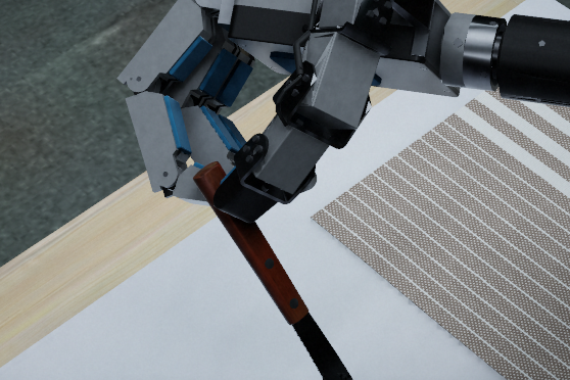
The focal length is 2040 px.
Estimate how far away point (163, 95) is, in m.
1.139
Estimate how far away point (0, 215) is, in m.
2.475
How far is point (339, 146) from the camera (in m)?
1.076
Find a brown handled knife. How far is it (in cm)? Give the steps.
Position in the image: (274, 285)
Edges: (261, 283), (284, 269)
Apparent size = √((284 − 261)² + (283 − 269)²) = 27 px
Physical size ≈ 1.5 cm
Depth = focal length × physical size ÷ apparent size = 2040 × 1.5 ÷ 27 = 113.3 cm
